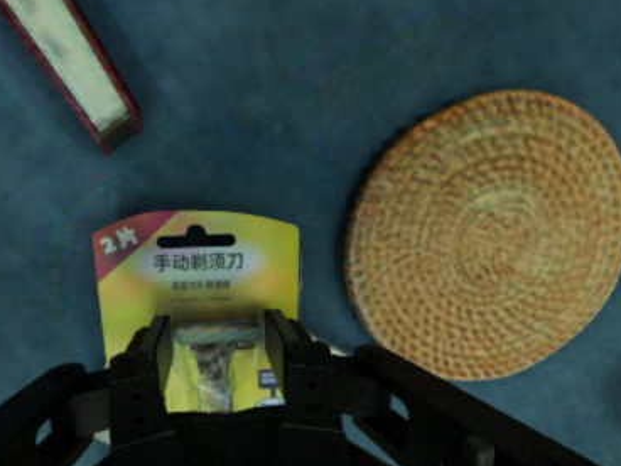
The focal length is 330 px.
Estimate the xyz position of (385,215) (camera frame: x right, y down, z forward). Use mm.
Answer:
(32, -7, 192)

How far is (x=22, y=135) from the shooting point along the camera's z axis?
13.6 centimetres

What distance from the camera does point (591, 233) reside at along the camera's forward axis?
0.23 m

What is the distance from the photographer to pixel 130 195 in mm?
156

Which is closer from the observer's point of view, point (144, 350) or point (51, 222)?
point (144, 350)

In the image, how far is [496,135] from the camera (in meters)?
0.21

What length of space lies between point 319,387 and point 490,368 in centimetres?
17.9

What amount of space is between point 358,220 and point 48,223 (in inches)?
6.42

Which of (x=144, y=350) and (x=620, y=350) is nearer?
(x=144, y=350)

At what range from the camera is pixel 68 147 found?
0.14 metres

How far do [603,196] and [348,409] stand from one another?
0.20 m

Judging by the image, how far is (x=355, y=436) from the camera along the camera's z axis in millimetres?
214

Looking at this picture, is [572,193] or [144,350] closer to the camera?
[144,350]

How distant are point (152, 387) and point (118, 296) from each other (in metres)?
0.08

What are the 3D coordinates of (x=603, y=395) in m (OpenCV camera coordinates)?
(0.171, 0.106, 0.261)

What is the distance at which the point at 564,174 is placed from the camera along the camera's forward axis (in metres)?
0.22

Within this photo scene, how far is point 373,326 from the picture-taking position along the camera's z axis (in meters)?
0.20
